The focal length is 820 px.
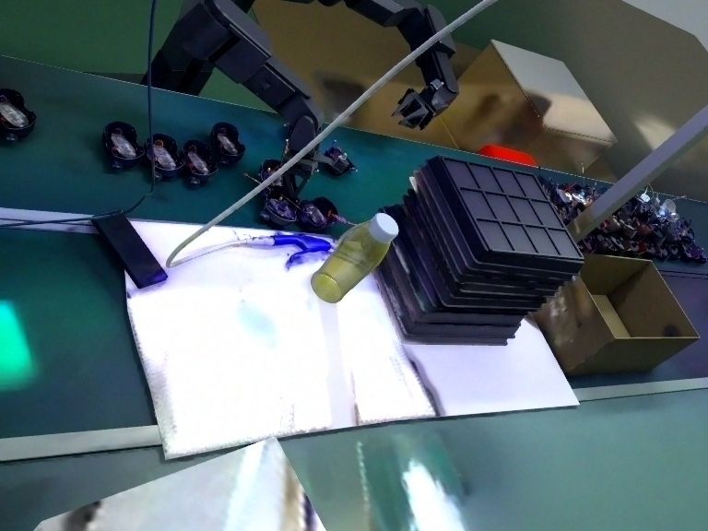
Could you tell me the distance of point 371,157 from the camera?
2.272 meters

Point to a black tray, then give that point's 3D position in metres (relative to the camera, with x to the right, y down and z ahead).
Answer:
(484, 213), at (0.279, -0.111, 1.761)

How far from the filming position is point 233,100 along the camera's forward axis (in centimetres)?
341.1

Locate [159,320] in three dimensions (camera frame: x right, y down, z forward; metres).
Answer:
(-0.353, 0.099, 1.492)

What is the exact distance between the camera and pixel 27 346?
132.1 cm

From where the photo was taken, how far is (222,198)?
1.810 metres

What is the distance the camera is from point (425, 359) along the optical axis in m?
1.860

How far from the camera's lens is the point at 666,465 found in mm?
2192

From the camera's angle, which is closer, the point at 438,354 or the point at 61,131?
the point at 61,131

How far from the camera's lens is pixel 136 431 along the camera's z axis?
133.2 centimetres

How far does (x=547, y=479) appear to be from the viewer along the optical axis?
6.138ft

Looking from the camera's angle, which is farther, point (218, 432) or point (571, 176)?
point (571, 176)

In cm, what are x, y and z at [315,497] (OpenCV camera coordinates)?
(-6.8, 41.4, 147.0)

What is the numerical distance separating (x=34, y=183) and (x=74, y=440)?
525mm

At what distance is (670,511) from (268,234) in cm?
123.1

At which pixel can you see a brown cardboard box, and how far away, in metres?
(632,317), 2.494 metres

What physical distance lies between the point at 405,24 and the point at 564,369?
42.86 inches

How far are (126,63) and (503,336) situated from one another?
6.286 ft

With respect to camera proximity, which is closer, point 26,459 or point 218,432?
point 26,459
